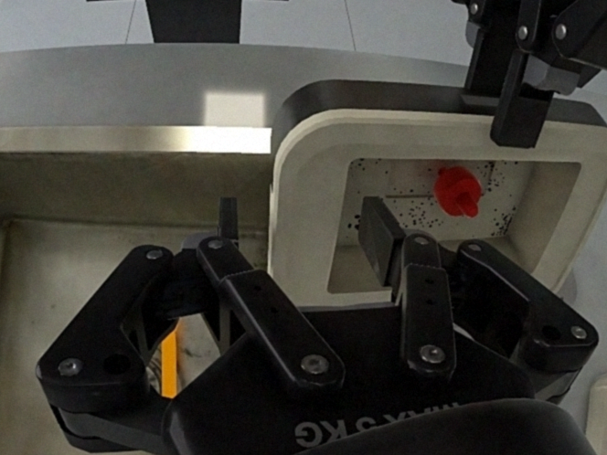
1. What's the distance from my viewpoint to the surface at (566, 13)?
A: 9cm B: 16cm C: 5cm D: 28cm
A
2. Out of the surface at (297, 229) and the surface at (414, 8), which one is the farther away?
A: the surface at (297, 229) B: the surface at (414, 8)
B
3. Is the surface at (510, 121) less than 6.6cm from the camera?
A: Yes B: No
B
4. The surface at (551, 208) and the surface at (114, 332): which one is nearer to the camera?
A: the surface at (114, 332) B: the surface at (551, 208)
A
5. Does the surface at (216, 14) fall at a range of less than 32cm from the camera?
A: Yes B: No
B
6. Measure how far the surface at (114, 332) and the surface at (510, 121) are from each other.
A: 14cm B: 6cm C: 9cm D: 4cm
A
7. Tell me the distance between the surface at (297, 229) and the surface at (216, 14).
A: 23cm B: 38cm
B
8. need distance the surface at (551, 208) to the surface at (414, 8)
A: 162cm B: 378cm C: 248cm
A
